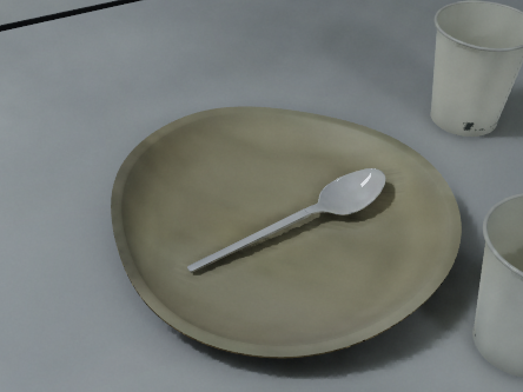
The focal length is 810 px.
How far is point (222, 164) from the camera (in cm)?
62.6
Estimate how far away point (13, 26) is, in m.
0.810
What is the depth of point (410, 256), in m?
0.542
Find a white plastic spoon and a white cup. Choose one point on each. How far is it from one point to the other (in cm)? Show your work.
White plastic spoon: at (361, 194), depth ~ 59.4 cm
White cup: at (476, 99), depth ~ 63.4 cm
Gap across the image ~ 12.3 cm
Depth gap = 63.4 - 59.4 = 4.0 cm
Distance = sqrt(gap across the image**2 + depth gap**2) = sqrt(12.3**2 + 4.0**2) = 12.9 cm
